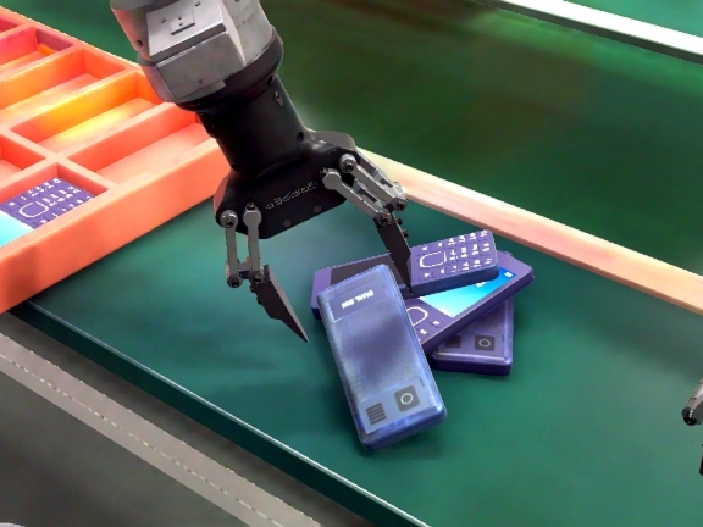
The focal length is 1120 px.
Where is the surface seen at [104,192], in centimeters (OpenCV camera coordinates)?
(-18.8, -5.4, 85.1)

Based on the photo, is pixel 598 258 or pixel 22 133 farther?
pixel 22 133

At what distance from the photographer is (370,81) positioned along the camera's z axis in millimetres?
1113

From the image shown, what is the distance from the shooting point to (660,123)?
1.043 metres

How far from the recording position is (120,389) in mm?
1833

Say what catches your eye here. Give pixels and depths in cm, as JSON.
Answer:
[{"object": "beige rail", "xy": [604, 264], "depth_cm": 83.9}, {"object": "blue phone", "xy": [387, 355], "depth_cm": 70.8}]

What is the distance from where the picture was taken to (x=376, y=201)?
68.6cm

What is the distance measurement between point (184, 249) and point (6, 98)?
10.57 inches

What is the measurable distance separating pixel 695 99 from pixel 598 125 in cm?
11.7

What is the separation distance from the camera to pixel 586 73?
1.130 metres

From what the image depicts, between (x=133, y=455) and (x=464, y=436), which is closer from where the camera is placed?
(x=464, y=436)

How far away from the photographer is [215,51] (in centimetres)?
52.8

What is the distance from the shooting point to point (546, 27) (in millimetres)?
1225

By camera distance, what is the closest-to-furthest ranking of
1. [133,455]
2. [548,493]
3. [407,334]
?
[548,493] < [407,334] < [133,455]

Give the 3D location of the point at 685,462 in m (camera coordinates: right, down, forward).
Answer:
(0.203, 0.121, 0.677)

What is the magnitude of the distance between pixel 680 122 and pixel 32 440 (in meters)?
1.134

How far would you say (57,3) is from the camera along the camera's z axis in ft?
4.171

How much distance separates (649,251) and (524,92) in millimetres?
283
